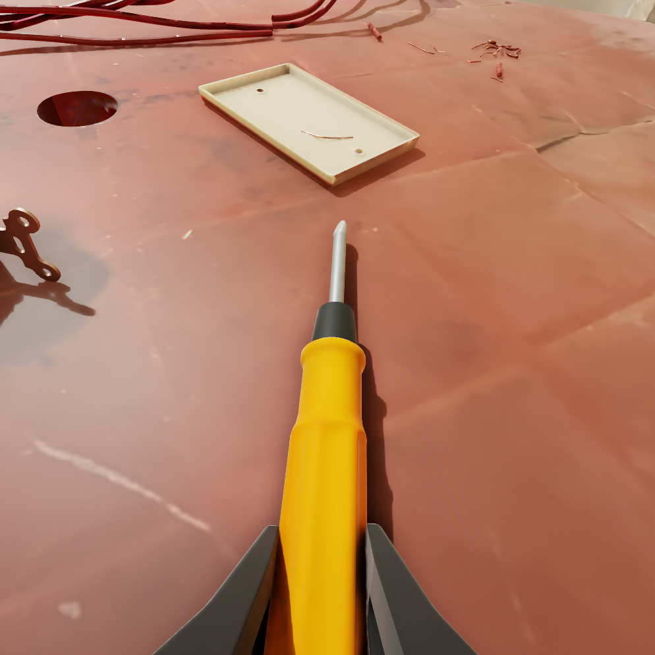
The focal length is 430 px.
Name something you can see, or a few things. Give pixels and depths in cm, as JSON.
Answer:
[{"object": "screwdriver", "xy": [319, 584], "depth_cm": 8.8}, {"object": "cream cover plate", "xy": [303, 99], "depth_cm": 26.6}, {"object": "red twisted wire", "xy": [319, 2], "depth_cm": 33.7}]

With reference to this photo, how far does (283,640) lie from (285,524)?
2.2cm

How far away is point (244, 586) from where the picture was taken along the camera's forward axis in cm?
7.7

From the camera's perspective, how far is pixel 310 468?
0.341ft

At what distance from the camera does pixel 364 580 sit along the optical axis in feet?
0.317

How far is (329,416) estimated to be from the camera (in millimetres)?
113

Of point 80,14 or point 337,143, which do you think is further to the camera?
point 80,14

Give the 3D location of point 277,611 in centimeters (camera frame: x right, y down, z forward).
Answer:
(-1.0, 5.8, 8.9)

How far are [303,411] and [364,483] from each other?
0.024 meters

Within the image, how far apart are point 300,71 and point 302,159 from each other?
0.105 metres

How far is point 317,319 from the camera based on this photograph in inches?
5.67

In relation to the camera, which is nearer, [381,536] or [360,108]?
[381,536]

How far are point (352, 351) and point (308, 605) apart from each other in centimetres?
6.6

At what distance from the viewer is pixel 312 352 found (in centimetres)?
13.0

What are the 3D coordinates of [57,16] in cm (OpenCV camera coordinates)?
(-17.9, -20.7, 28.5)

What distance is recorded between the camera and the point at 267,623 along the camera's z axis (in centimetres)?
8.9

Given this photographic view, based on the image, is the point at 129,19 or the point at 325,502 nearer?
the point at 325,502

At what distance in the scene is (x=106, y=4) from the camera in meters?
0.291
